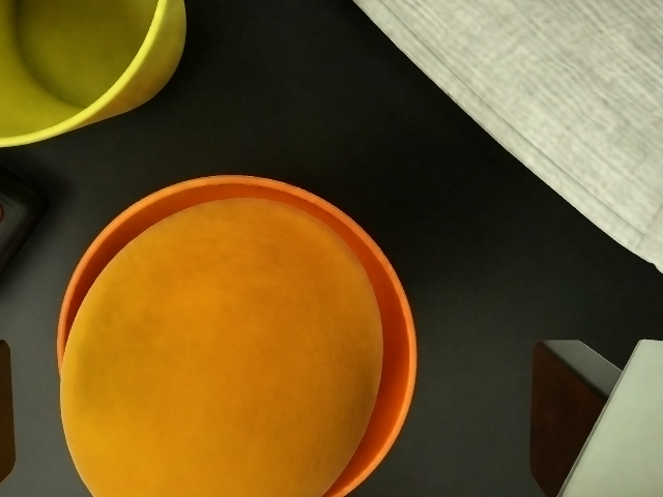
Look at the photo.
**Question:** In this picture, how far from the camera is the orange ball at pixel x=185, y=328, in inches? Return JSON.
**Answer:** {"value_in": 4.7}

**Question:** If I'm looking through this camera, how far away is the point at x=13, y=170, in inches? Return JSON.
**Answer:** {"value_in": 9.1}

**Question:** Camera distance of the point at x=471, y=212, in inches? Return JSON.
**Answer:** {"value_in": 9.3}

